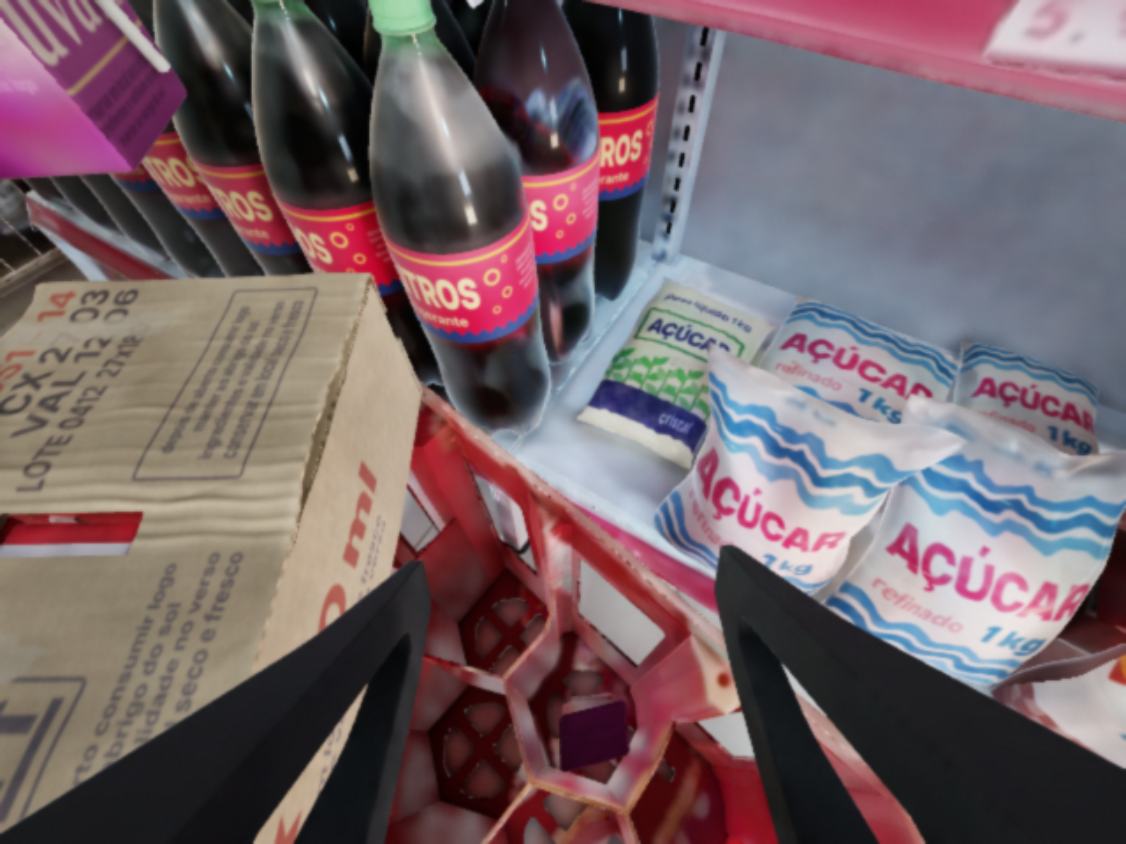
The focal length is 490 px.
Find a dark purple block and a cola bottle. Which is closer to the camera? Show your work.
Dark purple block: at (600, 737), depth ≈ 39.5 cm
Cola bottle: at (491, 291), depth ≈ 33.0 cm
Compare the depths: 33.0 < 39.5
Closer: cola bottle
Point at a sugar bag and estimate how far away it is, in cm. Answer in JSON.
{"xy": [671, 354], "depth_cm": 48.5}
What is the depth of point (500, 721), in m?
0.52
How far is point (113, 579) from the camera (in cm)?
16.5
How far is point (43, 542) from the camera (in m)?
0.18
